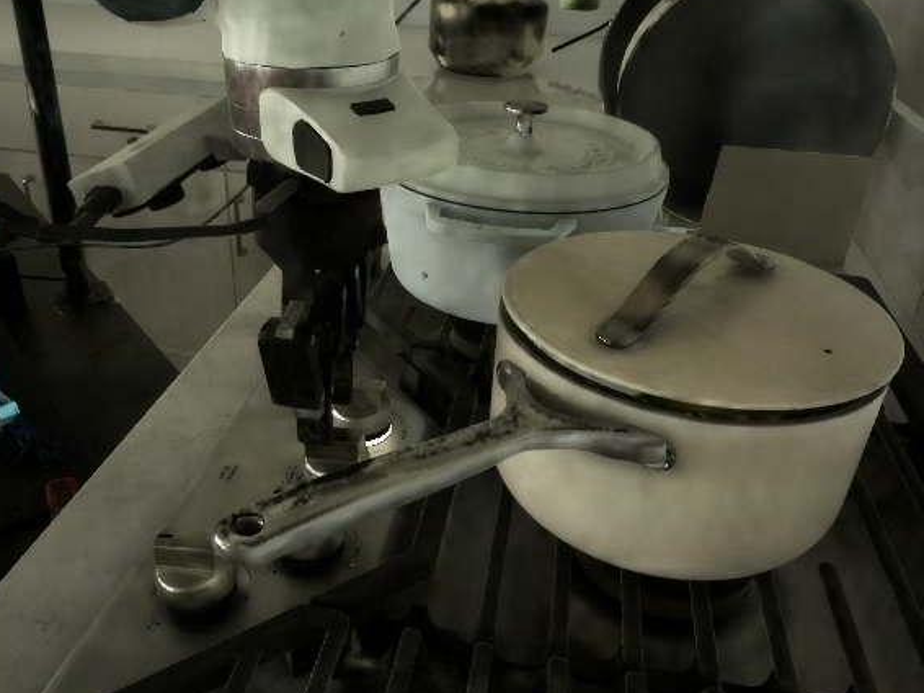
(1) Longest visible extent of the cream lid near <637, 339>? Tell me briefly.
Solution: Approximately 19.5 cm.
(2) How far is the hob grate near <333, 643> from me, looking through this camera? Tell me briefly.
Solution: Maybe 39.7 cm.
